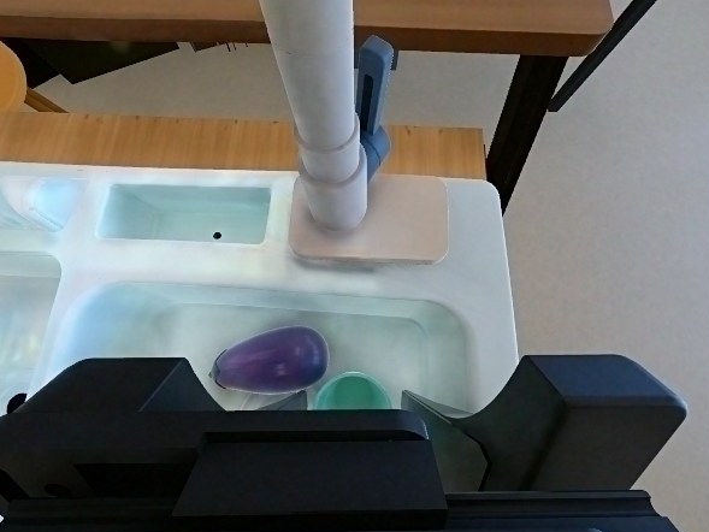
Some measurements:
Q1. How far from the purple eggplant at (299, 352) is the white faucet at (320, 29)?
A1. Roughly 0.142 meters.

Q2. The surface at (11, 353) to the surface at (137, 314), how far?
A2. Roughly 0.099 meters.

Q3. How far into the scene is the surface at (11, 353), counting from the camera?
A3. Roughly 0.193 meters.

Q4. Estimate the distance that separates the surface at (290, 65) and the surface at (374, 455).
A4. Roughly 0.078 meters.

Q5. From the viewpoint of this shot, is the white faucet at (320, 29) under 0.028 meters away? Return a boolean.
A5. False

